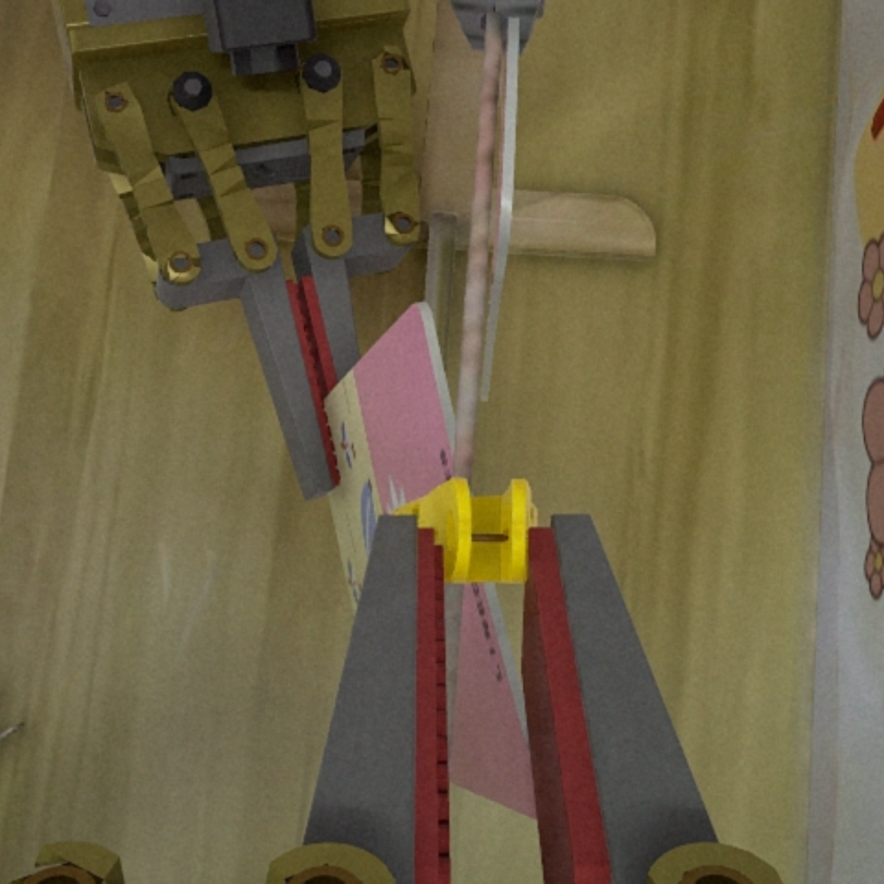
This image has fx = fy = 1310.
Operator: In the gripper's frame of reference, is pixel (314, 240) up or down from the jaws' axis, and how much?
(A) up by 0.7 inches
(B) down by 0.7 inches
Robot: (B) down by 0.7 inches
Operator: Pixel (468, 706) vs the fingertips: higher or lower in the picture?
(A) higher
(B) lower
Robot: (B) lower
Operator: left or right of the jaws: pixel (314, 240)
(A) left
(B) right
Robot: (A) left
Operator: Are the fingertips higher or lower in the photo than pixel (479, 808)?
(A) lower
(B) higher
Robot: (B) higher
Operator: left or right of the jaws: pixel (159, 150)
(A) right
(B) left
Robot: (B) left
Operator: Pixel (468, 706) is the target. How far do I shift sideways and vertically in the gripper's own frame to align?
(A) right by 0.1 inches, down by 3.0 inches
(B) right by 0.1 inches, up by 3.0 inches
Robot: (A) right by 0.1 inches, down by 3.0 inches
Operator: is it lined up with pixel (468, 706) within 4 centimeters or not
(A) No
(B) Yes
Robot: (A) No
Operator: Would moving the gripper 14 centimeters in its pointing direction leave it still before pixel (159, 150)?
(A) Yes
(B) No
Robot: (A) Yes
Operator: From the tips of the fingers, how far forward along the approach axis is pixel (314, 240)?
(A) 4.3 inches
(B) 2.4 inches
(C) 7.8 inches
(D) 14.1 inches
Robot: (C) 7.8 inches
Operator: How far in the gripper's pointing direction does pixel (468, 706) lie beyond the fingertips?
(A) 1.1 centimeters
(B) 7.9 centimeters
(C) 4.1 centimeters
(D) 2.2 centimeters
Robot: (B) 7.9 centimeters
